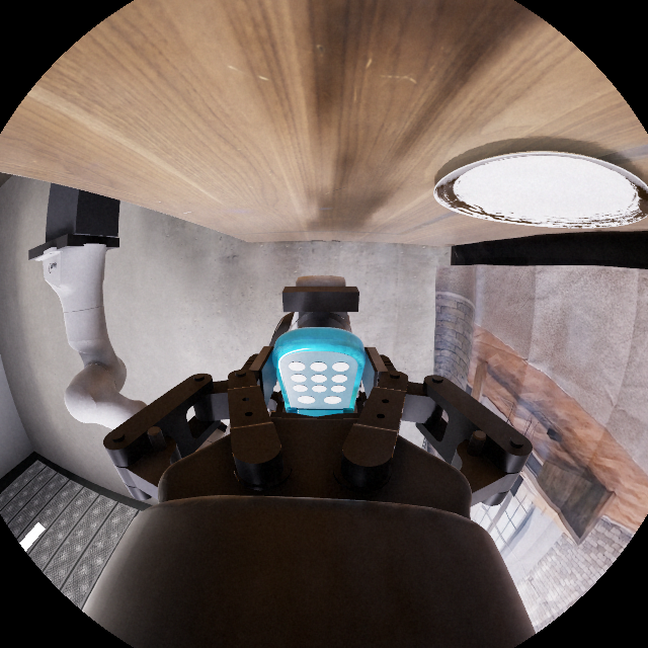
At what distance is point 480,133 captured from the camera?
0.400 feet

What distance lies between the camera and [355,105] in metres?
0.117

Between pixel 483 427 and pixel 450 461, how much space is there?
2.3cm

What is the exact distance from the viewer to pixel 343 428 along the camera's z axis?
76 mm

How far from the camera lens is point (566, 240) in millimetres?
319

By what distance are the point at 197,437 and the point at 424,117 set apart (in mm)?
216

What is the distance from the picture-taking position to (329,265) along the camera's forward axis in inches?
35.96

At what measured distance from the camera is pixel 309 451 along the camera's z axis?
0.216 feet

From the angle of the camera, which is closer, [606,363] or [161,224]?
[606,363]

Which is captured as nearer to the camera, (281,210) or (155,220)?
(281,210)

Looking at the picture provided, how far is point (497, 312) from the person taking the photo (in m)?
0.533

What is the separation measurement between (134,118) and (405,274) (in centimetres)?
93.9

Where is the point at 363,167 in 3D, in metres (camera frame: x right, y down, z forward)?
(0.039, -0.154, 0.221)

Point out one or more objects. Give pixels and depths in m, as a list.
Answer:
- teal rounded box (327,370): 0.143 m
- white plate (525,179): 0.168 m

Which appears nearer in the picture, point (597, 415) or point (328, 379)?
point (328, 379)

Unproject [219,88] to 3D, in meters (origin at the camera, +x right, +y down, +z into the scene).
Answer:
(-0.056, -0.126, 0.090)

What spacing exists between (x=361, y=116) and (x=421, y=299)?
89.4 cm

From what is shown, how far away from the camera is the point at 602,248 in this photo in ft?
0.785
